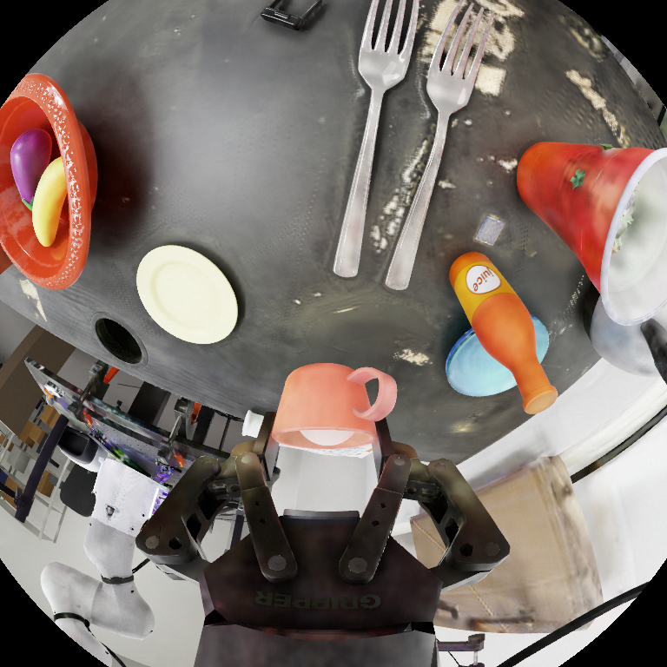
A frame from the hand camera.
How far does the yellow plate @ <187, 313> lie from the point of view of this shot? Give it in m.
Depth: 0.215 m.
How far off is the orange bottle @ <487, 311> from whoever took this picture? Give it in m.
0.124 m or so.
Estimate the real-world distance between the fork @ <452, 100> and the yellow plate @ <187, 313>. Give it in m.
It's about 0.245 m.
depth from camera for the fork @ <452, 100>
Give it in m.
Roughly 0.101 m from the viewpoint.
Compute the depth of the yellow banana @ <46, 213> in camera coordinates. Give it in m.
Estimated at 0.118 m.
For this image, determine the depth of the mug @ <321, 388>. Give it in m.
About 0.137 m.
